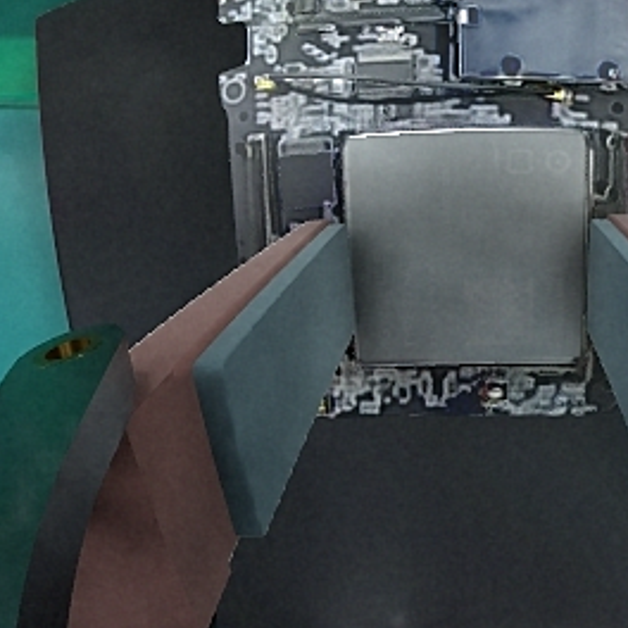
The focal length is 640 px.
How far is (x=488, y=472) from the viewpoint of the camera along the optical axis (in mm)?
183

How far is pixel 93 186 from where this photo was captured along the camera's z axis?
0.197 m

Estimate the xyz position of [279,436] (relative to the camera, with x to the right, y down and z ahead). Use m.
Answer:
(-0.004, 0.013, 0.069)

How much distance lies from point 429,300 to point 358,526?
0.368 feet

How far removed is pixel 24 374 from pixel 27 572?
25mm

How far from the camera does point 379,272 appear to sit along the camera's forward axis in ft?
0.362

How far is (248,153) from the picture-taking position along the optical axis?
0.114m

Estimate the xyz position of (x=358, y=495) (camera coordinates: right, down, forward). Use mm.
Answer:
(13, 57, 195)

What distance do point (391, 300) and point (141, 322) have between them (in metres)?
0.114

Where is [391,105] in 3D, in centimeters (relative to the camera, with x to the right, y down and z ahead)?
(1.2, -3.6, 10.6)

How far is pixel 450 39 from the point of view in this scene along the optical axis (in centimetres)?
10.2

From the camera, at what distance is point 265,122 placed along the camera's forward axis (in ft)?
0.368

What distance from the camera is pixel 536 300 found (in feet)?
0.343

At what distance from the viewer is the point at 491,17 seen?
9.6 cm

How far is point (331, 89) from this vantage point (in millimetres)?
108

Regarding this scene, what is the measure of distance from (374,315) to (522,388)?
0.099 ft

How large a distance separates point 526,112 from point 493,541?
139 millimetres
